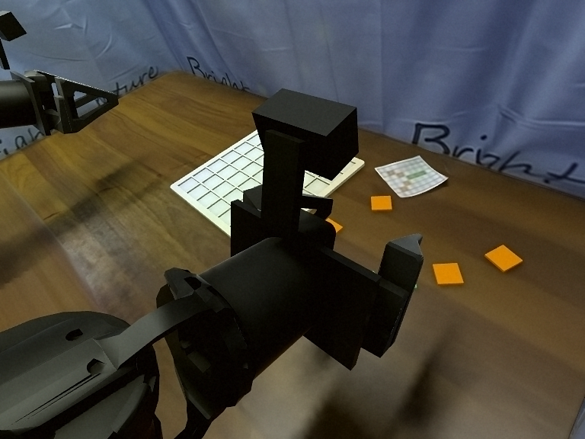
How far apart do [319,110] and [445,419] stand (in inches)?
10.91

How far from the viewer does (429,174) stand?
480 millimetres

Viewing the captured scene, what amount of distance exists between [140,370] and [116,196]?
538mm

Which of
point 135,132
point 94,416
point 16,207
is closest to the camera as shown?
point 94,416

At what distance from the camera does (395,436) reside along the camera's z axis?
280 millimetres

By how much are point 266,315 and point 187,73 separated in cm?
91.0

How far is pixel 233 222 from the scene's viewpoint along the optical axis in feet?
0.711

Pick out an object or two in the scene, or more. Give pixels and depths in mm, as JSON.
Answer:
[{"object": "orange square tile", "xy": [452, 277], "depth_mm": 365}, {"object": "pattern card", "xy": [421, 175], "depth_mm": 484}]

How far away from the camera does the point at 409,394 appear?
0.299 metres

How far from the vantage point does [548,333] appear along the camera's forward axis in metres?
0.314

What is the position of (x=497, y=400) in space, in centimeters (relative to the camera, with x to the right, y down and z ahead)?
(17.1, 15.1, 28.5)

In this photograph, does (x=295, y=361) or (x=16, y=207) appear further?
(x=16, y=207)

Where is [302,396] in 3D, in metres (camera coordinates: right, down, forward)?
(0.009, 0.163, 0.313)

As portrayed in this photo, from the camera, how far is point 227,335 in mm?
135

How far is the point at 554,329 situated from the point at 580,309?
0.119ft

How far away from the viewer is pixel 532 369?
296mm

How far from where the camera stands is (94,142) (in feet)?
2.391

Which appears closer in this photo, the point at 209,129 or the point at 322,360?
the point at 322,360
